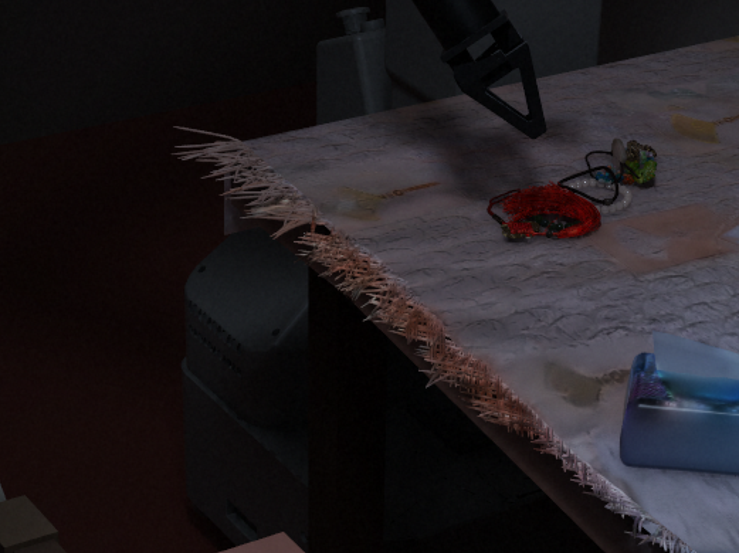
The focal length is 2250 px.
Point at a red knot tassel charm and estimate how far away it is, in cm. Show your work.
Location: (551, 197)
Edges: (488, 212), (597, 208)
Apparent size = √((597 - 488)² + (212 - 208)²) = 109 px
Physical size ≈ 9.8 cm
Distance from the camera = focal length · physical size / apparent size = 2250 · 9.8 / 109 = 202.3 cm
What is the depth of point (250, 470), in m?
2.687
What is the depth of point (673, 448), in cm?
167.2
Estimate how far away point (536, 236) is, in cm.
200.5
